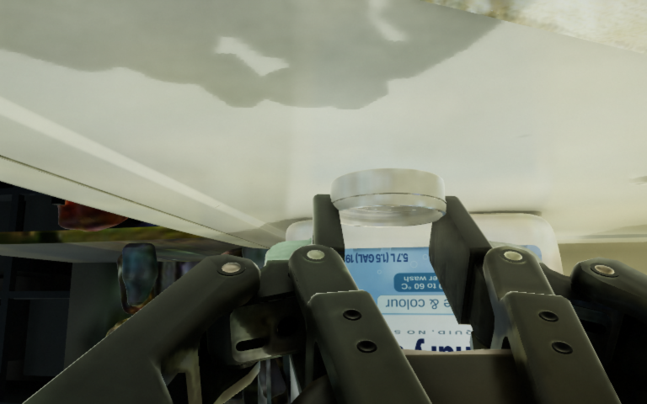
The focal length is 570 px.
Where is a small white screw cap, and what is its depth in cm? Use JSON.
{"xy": [360, 192], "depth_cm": 15.0}
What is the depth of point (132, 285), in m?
1.184
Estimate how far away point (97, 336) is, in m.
1.807
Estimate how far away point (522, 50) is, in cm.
15.6
